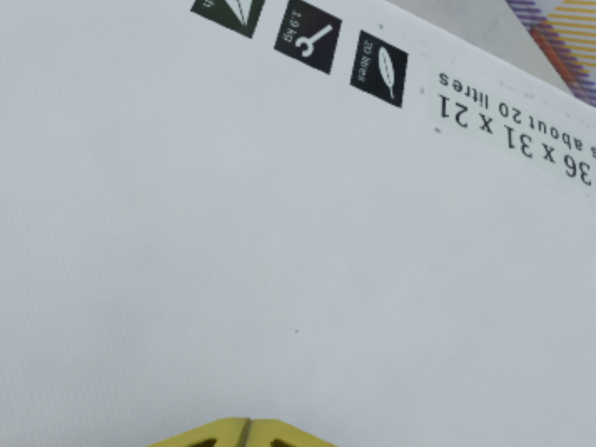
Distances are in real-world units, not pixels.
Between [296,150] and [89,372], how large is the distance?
0.265 ft

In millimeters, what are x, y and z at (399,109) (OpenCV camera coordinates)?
(35, -40, 189)

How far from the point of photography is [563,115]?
0.747ft

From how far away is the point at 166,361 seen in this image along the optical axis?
13.0 cm

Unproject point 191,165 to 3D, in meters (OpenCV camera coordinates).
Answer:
(-0.028, -0.016, 0.151)

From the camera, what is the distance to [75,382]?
122 millimetres

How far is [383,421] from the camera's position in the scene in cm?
14.5

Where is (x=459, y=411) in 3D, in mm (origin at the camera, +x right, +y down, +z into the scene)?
(45, 51, 155)

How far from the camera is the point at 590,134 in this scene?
23.1cm

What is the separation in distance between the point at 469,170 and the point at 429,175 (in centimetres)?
1.8

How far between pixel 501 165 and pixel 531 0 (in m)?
0.586

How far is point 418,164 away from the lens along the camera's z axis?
0.600ft

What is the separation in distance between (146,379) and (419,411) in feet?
0.232

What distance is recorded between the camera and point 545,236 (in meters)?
0.195

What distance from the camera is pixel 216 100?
16.2 cm

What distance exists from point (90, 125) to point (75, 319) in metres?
0.049

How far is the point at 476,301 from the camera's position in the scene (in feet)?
0.562
